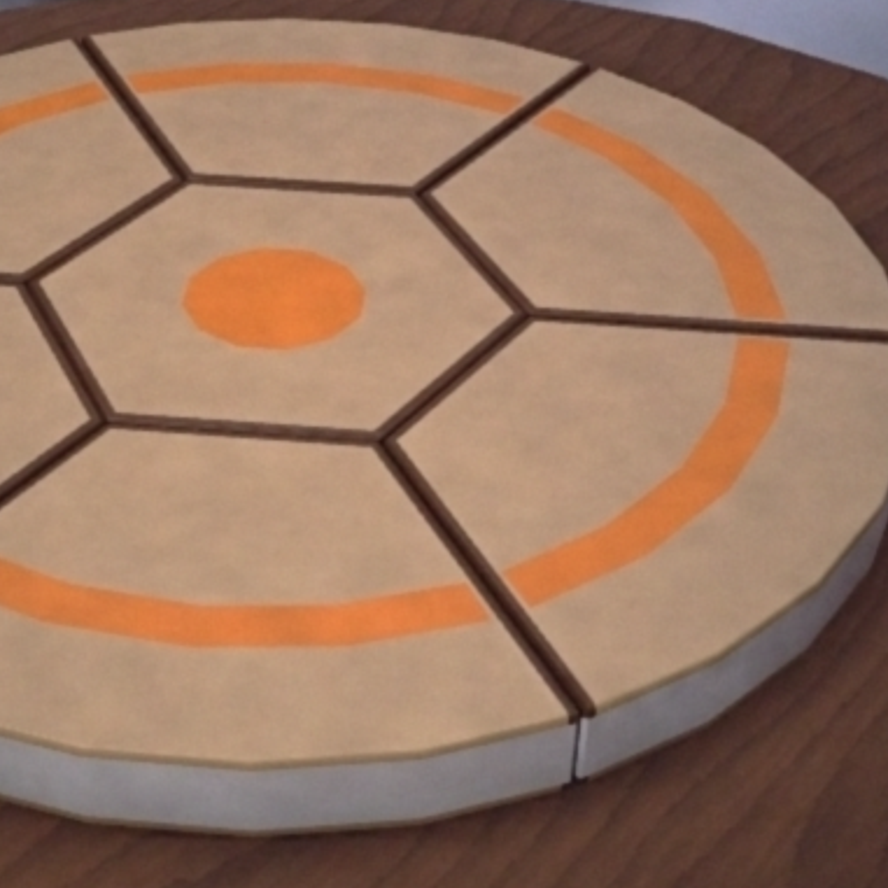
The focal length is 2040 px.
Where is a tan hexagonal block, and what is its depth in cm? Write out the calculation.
Location: (322, 346)
Edge pixels: (32, 297), (514, 329)
Size in the image = √((514 - 32)² + (329 - 297)²) = 483 px
Physical size ≈ 4.8 cm
Distance = focal length × physical size / size in the image = 2040 × 4.8 / 483 = 20.3 cm
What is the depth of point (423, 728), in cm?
15.6
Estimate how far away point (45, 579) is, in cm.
17.0
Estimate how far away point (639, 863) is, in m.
0.157
